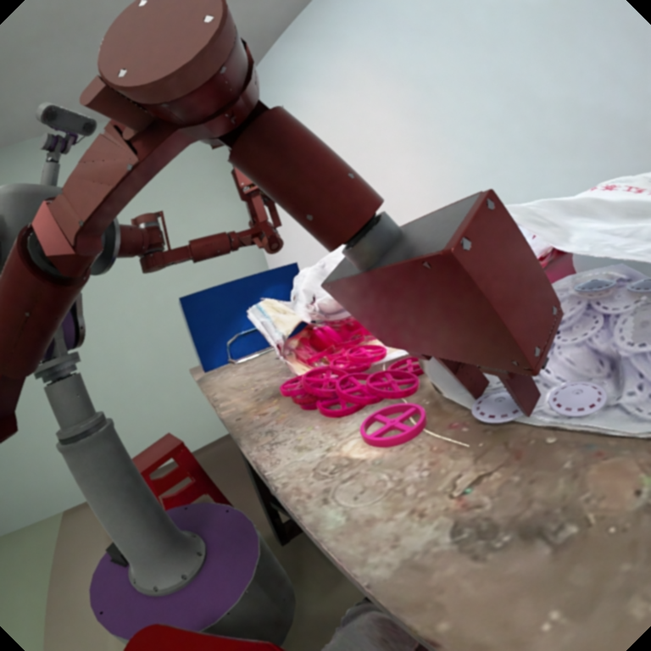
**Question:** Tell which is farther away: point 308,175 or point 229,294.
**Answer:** point 229,294

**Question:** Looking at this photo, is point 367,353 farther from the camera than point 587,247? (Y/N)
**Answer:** Y

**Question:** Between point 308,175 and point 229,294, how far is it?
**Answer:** approx. 0.813m

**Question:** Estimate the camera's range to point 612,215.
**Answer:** approx. 0.184m

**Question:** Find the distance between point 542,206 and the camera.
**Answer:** approx. 0.198m

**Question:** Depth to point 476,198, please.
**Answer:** approx. 0.115m

